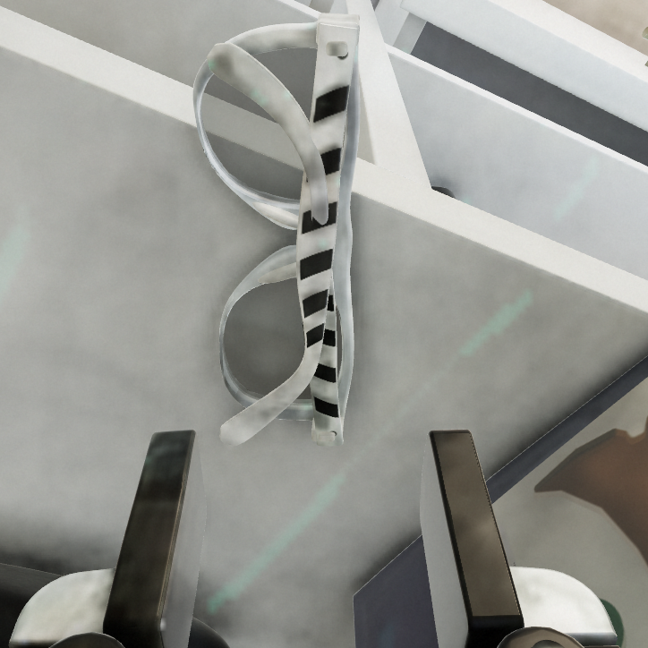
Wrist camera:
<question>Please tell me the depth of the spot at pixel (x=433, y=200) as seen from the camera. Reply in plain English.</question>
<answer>Its depth is about 21.4 centimeters.</answer>
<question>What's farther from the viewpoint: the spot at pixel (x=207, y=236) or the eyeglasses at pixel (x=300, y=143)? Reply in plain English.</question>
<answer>The more distant is the spot at pixel (x=207, y=236).</answer>
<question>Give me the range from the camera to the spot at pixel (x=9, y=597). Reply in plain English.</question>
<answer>It's 24.0 centimeters away.</answer>
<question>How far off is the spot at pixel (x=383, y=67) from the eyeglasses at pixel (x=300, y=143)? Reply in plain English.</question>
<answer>About 18.9 centimeters, straight-line.</answer>
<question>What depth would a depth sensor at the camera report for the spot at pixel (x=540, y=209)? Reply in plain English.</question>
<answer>Approximately 41.7 centimeters.</answer>
